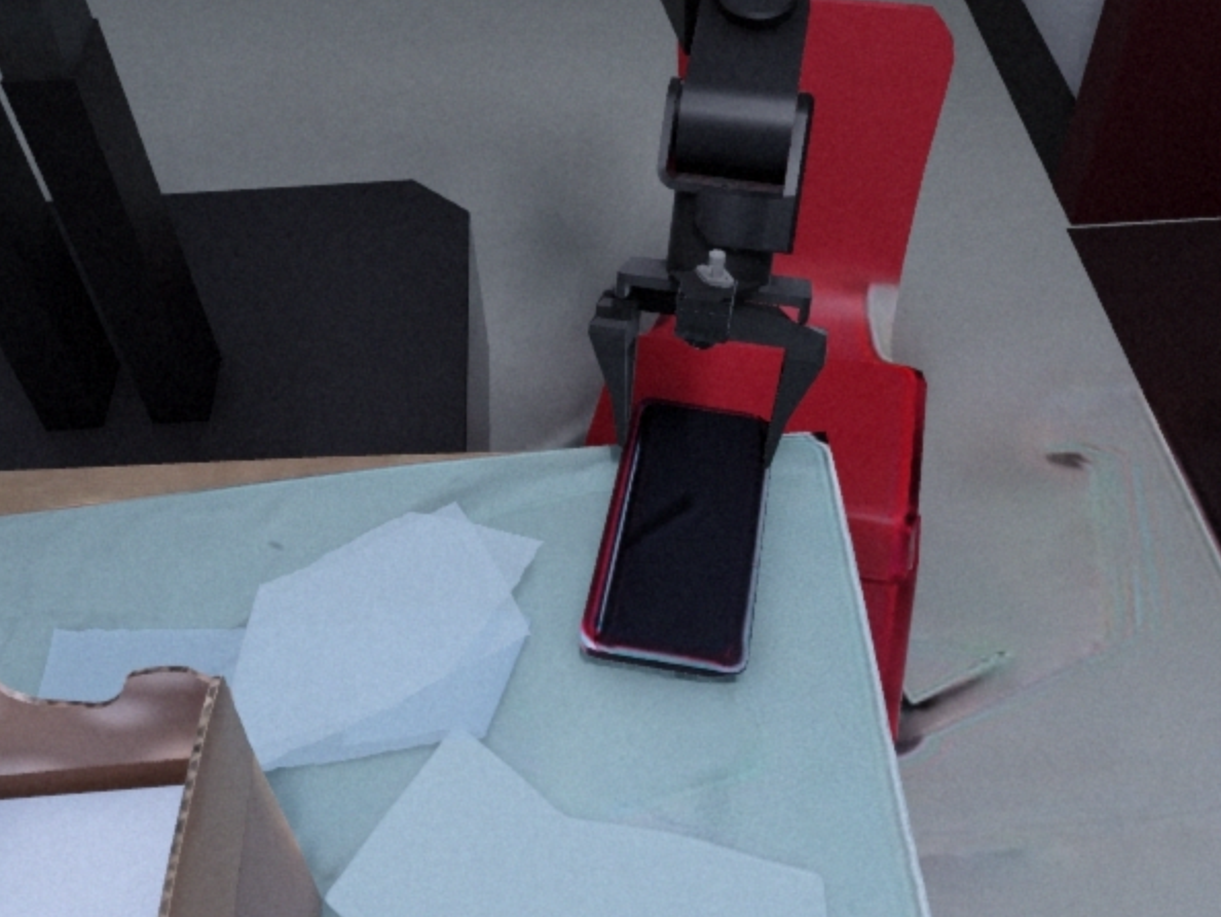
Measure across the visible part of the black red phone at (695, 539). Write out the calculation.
Actual span ≈ 8.5 cm
Edges: (604, 524), (762, 550)
Span in pixels = sqrt((762 - 604)^2 + (550 - 524)^2) = 160 px
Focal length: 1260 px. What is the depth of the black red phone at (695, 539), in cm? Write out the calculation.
Depth = focal length * actual span / span in pixels = 1260 * 8.5 / 160 = 66.9 cm
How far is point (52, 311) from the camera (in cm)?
103.6
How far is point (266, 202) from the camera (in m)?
1.342
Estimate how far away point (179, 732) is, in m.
0.448
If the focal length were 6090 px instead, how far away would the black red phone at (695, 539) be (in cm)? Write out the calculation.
Depth = focal length * actual span / span in pixels = 6090 * 8.5 / 160 = 323.5 cm
